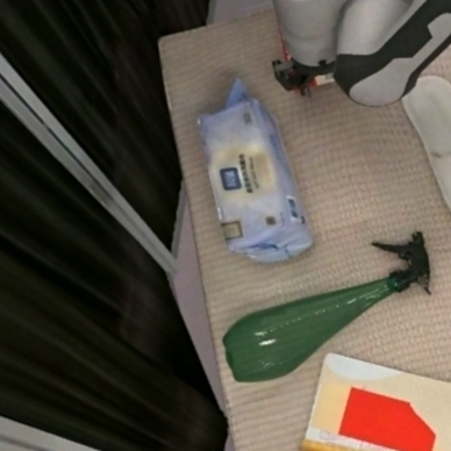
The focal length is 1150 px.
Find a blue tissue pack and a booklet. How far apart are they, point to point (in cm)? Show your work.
Blue tissue pack: pixel (237, 133), depth: about 159.1 cm
Booklet: pixel (445, 400), depth: about 155.8 cm
Difference in the image plane: about 46.2 cm
Depth difference = 159.1 - 155.8 = 3.3 cm
Total distance = sqrt(difference in the image plane^2 + depth difference^2) = sqrt(46.2^2 + 3.3^2) = 46.3 cm
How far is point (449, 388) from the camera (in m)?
1.56
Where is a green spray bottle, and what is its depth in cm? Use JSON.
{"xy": [273, 348], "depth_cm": 152.1}
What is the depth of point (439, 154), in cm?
165.5
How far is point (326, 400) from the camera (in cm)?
157.7
